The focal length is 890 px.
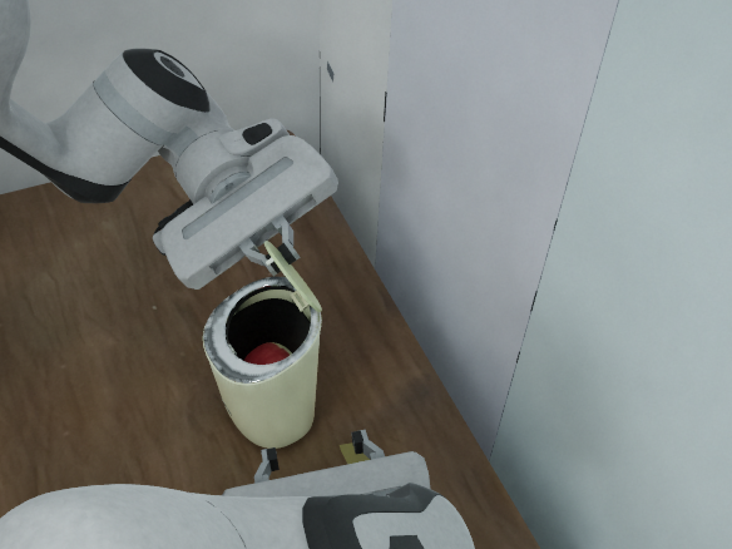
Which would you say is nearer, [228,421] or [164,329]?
[228,421]

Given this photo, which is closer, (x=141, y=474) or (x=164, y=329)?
(x=141, y=474)

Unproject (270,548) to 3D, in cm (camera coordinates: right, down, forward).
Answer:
(-5.0, 14.4, 46.7)

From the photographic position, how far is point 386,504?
1.906 ft

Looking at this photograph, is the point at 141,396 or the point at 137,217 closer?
the point at 141,396

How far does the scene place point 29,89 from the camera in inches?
48.01

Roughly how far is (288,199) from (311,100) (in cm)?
53.3

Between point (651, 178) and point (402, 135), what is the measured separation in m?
0.50

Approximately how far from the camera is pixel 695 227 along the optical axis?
67.8 cm

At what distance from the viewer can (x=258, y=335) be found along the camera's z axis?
1063 mm

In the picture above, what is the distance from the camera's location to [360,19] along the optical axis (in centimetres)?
118.6

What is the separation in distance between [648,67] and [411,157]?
509mm

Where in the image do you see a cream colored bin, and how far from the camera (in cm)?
[287, 306], 101.1 cm

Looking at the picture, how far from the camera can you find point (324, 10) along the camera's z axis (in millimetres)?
1307

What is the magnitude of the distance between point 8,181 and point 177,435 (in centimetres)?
51.6

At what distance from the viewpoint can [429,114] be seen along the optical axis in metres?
1.07

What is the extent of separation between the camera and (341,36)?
1271 mm

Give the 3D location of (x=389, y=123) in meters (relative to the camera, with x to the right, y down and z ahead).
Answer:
(0.031, -0.203, 1.198)
